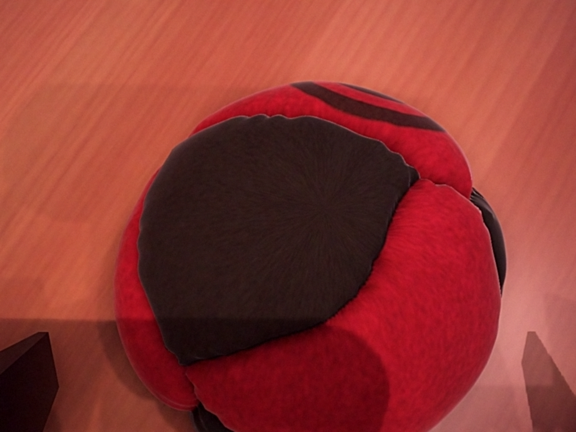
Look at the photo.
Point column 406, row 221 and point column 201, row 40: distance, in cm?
7.7 cm

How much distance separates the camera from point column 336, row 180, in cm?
6.2 cm

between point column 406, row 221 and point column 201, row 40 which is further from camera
Point column 201, row 40

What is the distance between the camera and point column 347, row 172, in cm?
6.2 cm

